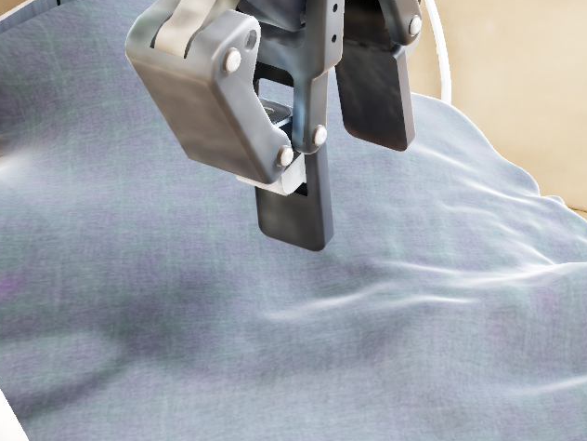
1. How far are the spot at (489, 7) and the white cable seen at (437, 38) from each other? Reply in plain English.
approx 1.1 inches
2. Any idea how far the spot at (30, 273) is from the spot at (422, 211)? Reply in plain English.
About 4.9 inches, straight-line.
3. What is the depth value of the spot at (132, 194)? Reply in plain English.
Roughly 30.1 inches from the viewpoint.
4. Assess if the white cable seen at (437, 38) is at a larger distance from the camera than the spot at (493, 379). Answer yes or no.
yes
